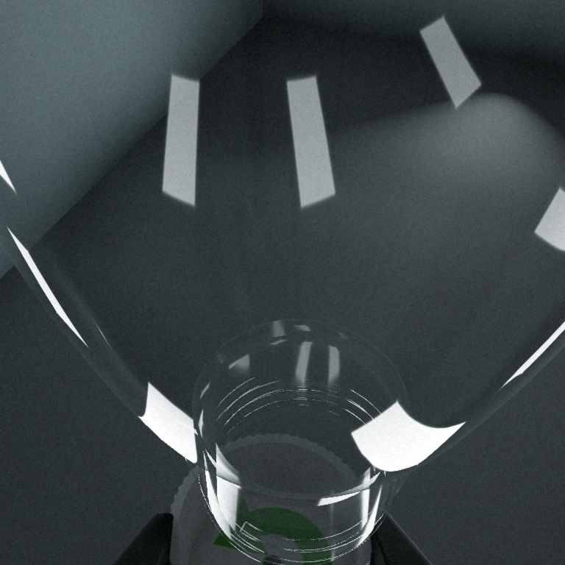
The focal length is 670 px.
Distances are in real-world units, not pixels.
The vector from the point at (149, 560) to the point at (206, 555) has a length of 2.8 centimeters.
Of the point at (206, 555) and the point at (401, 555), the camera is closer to the point at (401, 555).
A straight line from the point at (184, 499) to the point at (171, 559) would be 1.0 centimeters long.
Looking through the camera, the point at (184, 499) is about 10.4 centimeters away.
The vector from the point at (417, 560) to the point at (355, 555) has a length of 2.7 centimeters.
